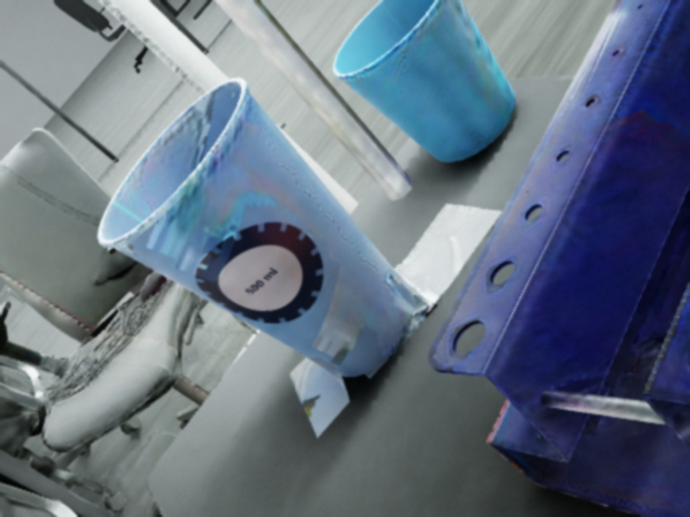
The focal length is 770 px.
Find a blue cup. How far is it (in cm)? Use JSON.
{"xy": [255, 238], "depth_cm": 31.0}
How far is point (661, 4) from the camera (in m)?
0.24
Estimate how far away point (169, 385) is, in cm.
189.3
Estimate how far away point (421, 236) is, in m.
0.42
